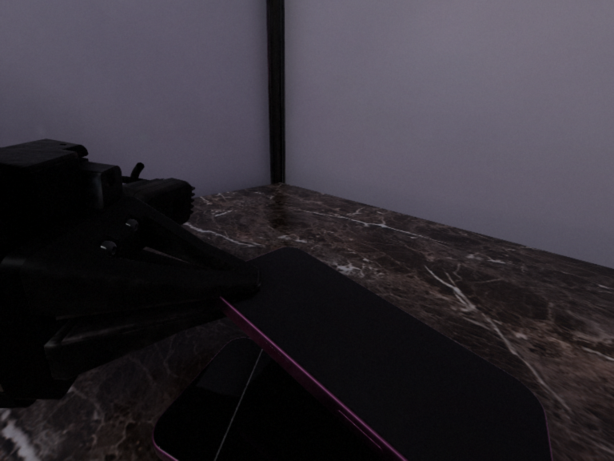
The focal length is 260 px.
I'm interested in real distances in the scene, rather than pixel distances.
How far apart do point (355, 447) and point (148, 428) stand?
110 millimetres

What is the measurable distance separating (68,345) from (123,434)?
0.076 metres

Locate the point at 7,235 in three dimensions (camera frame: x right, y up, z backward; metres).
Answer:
(-0.112, -0.002, -0.098)

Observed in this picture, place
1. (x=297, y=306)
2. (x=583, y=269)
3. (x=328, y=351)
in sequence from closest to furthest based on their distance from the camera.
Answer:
(x=328, y=351), (x=297, y=306), (x=583, y=269)

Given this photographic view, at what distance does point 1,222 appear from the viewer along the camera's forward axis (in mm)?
88

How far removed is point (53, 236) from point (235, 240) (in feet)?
0.881

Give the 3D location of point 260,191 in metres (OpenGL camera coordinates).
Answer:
(-0.110, 0.091, -0.616)

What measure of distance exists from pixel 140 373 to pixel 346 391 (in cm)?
14.8

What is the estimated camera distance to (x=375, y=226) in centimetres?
42.8

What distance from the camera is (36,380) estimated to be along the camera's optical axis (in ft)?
0.331

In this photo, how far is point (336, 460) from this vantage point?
0.107m

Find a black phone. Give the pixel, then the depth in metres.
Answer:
(418, 387), 0.101 metres

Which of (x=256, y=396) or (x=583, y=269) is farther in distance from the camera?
(x=583, y=269)

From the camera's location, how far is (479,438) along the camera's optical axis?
89 millimetres

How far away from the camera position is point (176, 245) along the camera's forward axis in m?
0.135

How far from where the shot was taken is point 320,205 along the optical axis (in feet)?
1.730

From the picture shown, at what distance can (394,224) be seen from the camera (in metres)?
0.438

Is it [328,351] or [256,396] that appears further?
[256,396]
